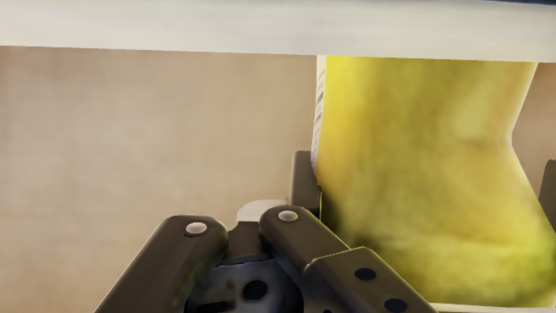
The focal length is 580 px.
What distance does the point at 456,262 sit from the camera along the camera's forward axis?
0.117 m

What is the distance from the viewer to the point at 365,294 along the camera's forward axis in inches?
3.46

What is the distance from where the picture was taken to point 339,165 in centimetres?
13.4

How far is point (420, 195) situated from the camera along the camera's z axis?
0.123m

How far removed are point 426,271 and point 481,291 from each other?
0.038ft

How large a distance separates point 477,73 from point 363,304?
0.075 meters

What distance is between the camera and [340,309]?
0.293 feet

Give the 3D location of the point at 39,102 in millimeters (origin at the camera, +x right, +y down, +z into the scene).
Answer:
(-86, -19, 211)

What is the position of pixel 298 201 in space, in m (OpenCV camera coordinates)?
(0.005, 0.010, 0.131)

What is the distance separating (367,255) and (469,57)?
3.9cm

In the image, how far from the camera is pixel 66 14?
2.43 inches

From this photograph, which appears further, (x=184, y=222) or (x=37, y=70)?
(x=37, y=70)

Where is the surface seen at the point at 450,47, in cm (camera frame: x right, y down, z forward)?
(2.1, -1.3, 7.0)

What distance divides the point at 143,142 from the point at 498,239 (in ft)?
0.435

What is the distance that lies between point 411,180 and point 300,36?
6.6 centimetres

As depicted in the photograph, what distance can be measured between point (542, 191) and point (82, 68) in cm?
15.9

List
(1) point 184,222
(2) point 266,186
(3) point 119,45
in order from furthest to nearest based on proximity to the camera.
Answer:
(2) point 266,186
(1) point 184,222
(3) point 119,45

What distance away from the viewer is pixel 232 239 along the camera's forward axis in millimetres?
121

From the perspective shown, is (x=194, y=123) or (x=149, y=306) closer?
(x=149, y=306)

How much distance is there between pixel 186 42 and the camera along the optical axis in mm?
73

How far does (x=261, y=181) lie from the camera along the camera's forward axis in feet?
0.684

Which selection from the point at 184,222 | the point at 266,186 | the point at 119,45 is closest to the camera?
the point at 119,45
